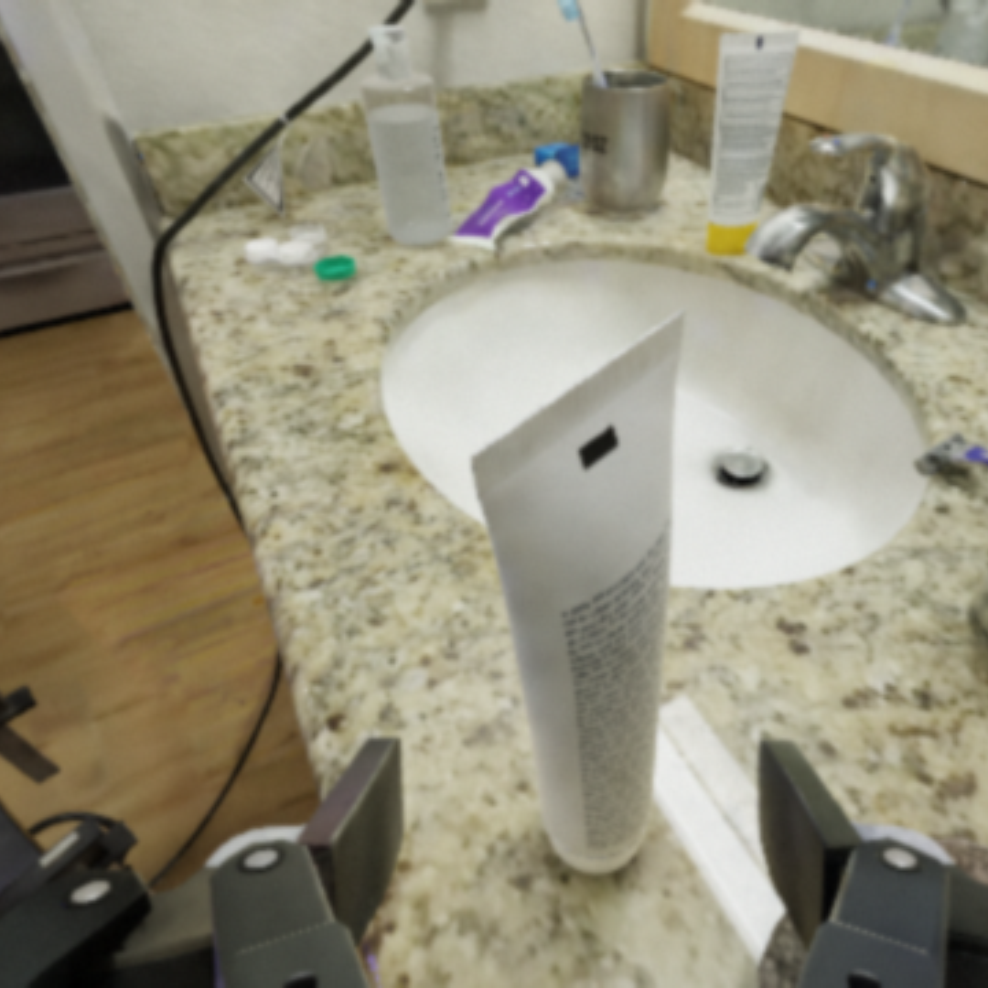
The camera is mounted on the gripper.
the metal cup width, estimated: 0.08 metres
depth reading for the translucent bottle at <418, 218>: 0.60 metres
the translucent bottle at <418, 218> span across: 0.06 metres
